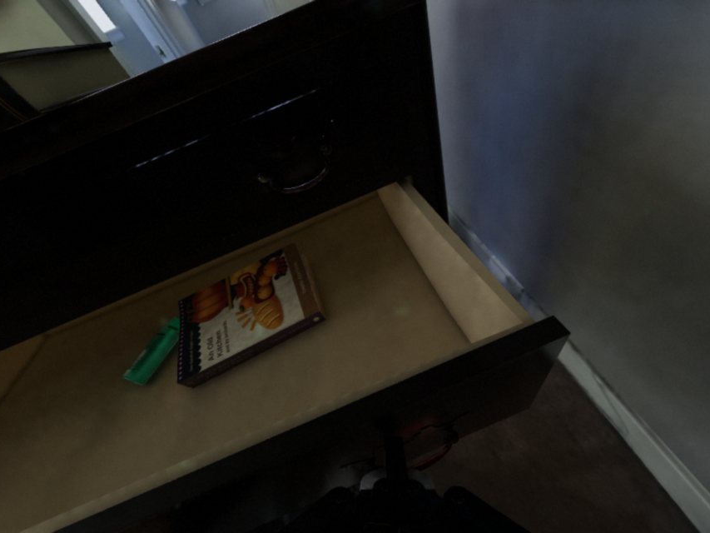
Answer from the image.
Operator: Along the viewing direction, how far away is the green bottle at <167, 335>? Report lengths in cm. Roughly is fine. Return JSON.
Robot: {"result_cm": 43}
Operator: Distance of pixel <414, 62> relative to pixel <36, 75>? Report lengths in cm. Roughly is fine. Return JSON.
Robot: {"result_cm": 25}
Operator: checking depth order, the book at <250, 322> or the dresser drawer at <146, 227> nearer the camera? Return JSON.
Robot: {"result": "dresser drawer"}
